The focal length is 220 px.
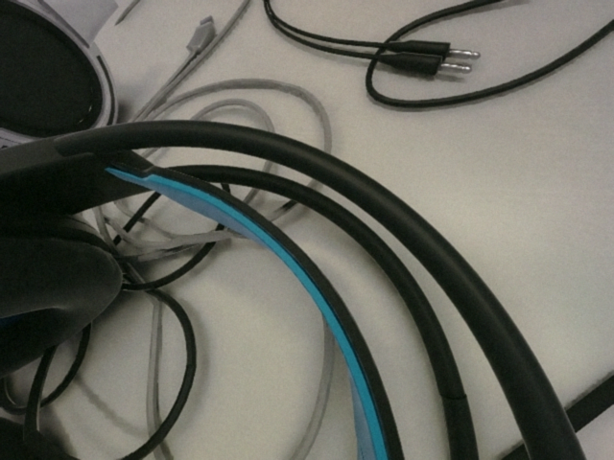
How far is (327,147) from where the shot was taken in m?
0.107

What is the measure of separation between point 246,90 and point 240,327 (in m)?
0.145

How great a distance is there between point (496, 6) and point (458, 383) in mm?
172

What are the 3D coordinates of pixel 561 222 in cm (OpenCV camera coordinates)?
(8.6, -0.2, 7.5)

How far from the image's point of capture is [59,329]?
102 millimetres

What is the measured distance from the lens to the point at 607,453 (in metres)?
0.057

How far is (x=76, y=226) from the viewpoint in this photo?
0.086 meters

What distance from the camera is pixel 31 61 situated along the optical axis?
125 mm

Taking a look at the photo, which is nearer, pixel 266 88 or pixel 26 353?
pixel 26 353

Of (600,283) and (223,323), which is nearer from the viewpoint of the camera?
(600,283)

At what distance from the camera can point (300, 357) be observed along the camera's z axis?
8.5cm

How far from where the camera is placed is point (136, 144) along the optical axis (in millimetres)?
63

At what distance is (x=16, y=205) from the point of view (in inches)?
2.79

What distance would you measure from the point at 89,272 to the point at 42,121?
126mm

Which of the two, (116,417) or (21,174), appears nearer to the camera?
(21,174)

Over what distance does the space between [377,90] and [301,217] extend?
0.078 m

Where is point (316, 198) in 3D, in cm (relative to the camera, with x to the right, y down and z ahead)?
(0.3, -1.1, 8.1)
